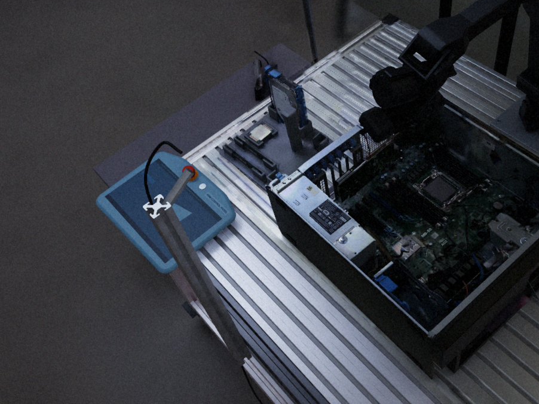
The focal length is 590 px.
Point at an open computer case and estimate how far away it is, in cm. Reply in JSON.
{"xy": [488, 195], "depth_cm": 127.5}
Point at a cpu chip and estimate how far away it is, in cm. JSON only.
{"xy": [262, 132], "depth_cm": 148.2}
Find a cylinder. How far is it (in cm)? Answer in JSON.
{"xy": [259, 67], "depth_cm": 206.8}
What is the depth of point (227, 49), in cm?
276.4
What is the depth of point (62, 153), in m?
2.489
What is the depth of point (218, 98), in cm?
204.4
